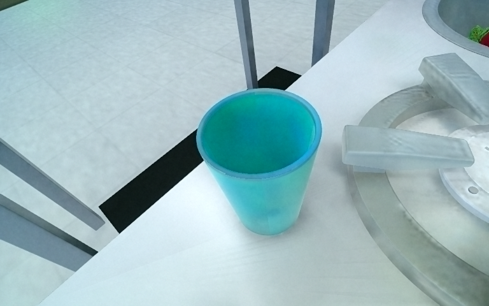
Tell me if the teal cup would slide into a 7.4 centimeters opening without touching the sides.
Answer: Yep.
Tell me how far into the scene the teal cup sits, measured from the camera.
Answer: 12 centimeters.
